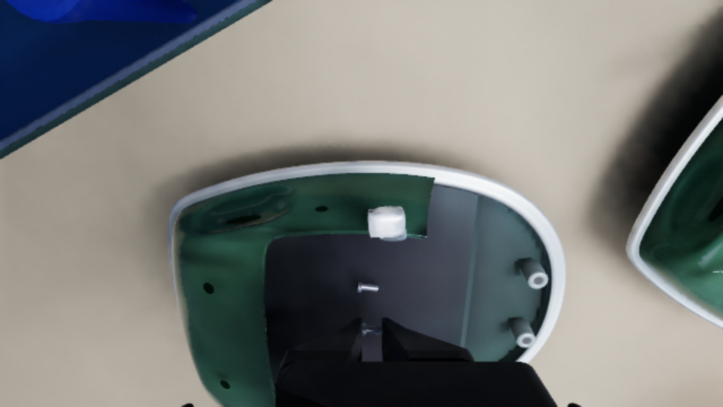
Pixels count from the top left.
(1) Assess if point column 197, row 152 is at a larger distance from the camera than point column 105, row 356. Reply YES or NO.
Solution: NO
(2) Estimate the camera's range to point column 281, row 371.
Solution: Its depth is about 11.8 centimetres.
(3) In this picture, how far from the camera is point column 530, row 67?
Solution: Estimated at 19.8 centimetres.
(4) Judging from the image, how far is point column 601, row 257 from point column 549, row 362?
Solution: About 7.7 centimetres.
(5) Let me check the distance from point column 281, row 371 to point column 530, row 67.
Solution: It comes to 16.7 centimetres.
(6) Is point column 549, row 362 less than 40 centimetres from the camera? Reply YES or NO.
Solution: YES
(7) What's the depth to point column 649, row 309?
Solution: About 25.2 centimetres.
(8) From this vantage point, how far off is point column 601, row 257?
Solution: Depth: 23.9 centimetres.
